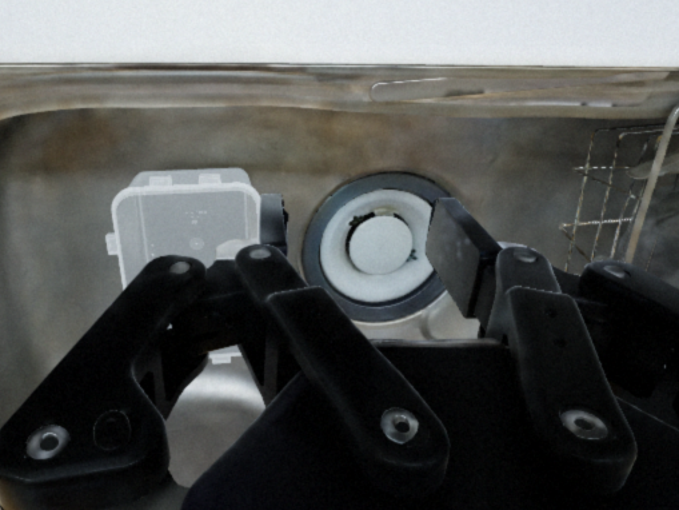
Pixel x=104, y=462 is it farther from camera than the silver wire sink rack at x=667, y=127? no
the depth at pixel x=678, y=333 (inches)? 4.3
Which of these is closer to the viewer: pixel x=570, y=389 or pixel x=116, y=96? pixel x=570, y=389
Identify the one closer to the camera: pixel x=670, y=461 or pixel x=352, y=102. pixel x=670, y=461
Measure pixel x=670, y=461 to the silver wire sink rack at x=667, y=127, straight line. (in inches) 12.6
